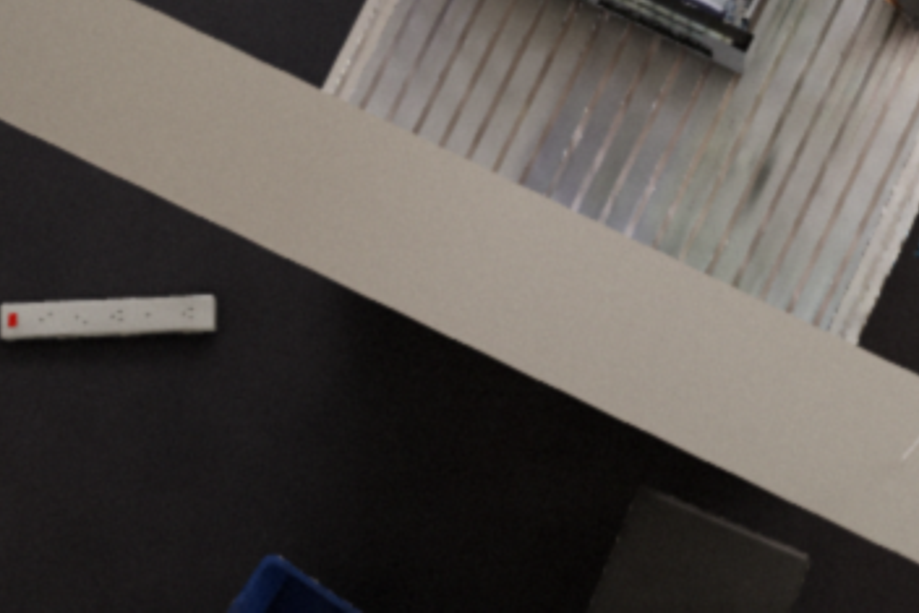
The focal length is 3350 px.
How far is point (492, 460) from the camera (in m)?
5.29
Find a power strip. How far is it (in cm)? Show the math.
Location: (19, 319)
Endpoints: (0, 322), (216, 313)
Apparent size = √((216 − 0)² + (322 − 313)²) = 216 px
Real size ≈ 34.2 cm
Depth = focal length × real size / apparent size = 3350 × 34.2 / 216 = 530.4 cm
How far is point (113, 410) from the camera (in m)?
5.31
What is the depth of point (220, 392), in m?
5.32
